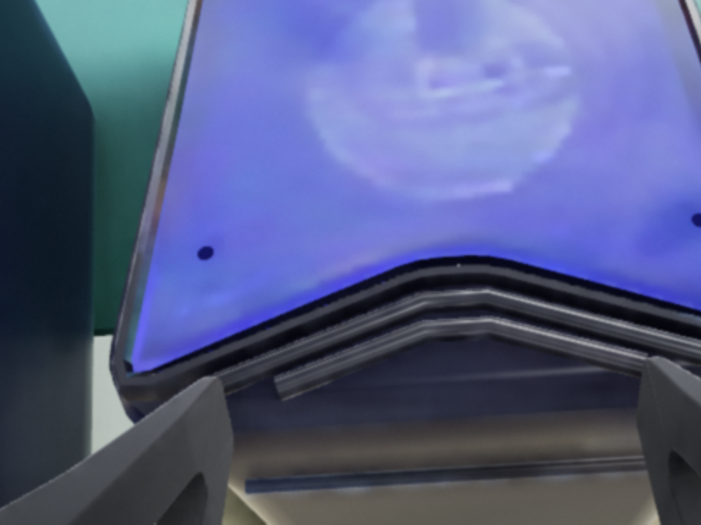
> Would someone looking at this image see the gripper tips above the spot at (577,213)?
No.
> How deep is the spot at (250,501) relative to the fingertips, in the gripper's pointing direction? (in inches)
Approx. 1.2 inches.
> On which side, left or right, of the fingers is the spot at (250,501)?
I'm going with left.
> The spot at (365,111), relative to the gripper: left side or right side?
From what I can see, left.
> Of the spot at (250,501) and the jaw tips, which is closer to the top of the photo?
The jaw tips are closer to the top edge than the spot at (250,501).
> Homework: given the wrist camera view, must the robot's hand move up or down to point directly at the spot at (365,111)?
In the picture, up.
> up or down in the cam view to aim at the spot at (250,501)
Nudge it down.
